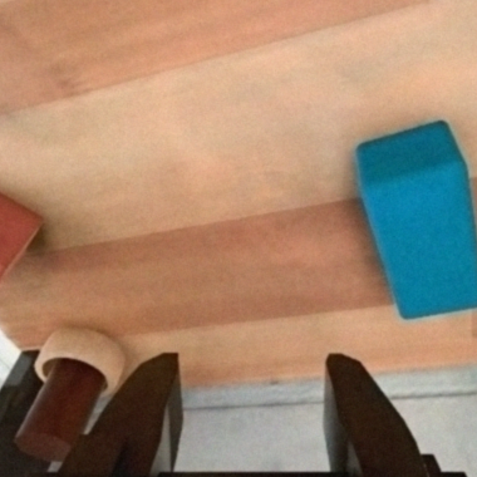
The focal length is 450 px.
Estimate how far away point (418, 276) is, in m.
0.148
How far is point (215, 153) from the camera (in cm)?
15.8
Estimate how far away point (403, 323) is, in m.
0.205
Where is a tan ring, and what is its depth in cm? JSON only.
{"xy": [67, 344], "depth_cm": 21.9}
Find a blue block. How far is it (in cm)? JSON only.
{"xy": [421, 219], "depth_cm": 13.3}
